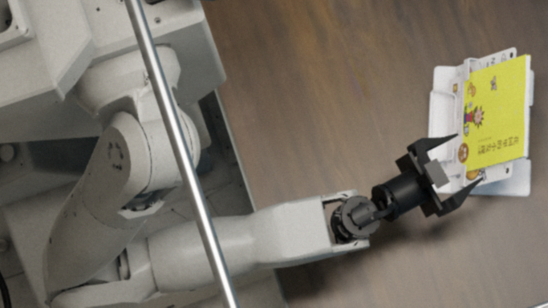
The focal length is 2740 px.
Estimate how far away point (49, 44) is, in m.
3.73
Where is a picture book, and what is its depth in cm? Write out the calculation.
Position in the image: (505, 107)
Edges: (486, 167), (489, 66)
Size in the image = √((489 − 486)² + (167 − 66)²) = 101 px
Actual size ≈ 16.4 cm
Depth = focal length × actual size ÷ size in the image = 2740 × 16.4 ÷ 101 = 444.9 cm
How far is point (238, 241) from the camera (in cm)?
419.3
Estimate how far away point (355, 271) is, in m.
4.45
